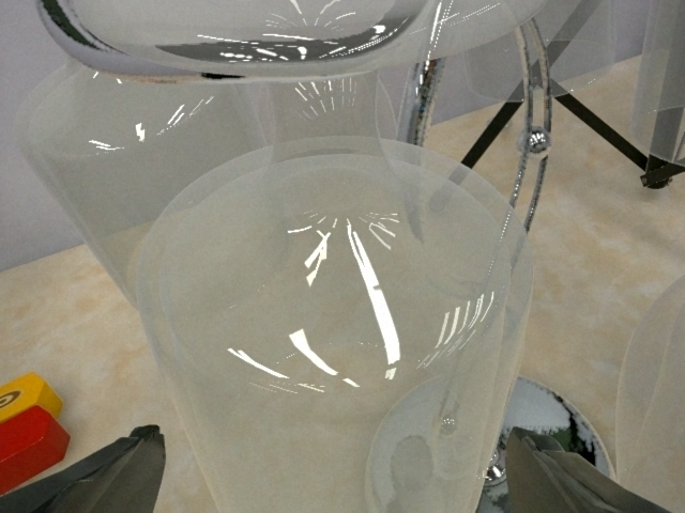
[INFO] the black music stand at pixel (657,169) depth: 48.8 cm.
[INFO] pixel (452,91) depth: 70.4 cm.
[INFO] line length pixel (96,356) to the black music stand at pixel (657,169): 52.6 cm.
[INFO] distance pixel (622,181) to pixel (106,406): 52.0 cm.
[INFO] range pixel (77,500) to pixel (2,366): 50.7 cm.
[INFO] distance camera to pixel (622,181): 55.3 cm.
